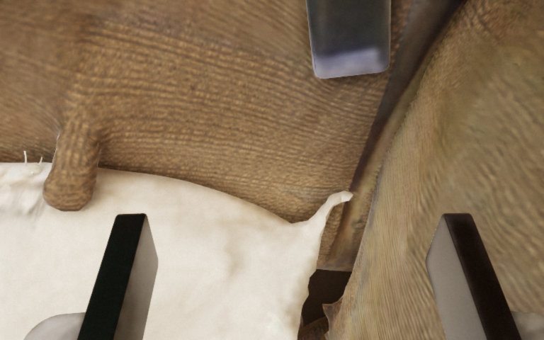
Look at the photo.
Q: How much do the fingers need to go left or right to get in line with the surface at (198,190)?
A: 5.4 centimetres left
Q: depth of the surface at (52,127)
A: around 27.3 centimetres
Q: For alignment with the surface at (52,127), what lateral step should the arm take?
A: 12.9 centimetres left
